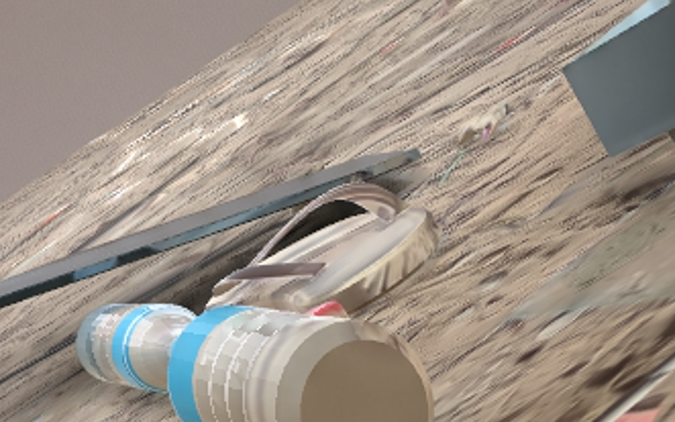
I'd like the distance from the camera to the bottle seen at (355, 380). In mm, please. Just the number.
846
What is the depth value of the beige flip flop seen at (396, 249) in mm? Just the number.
1240
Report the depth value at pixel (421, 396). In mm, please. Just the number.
860
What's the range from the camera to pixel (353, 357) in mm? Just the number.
845
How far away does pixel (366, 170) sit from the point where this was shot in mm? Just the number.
1519
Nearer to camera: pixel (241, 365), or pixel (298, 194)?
pixel (241, 365)
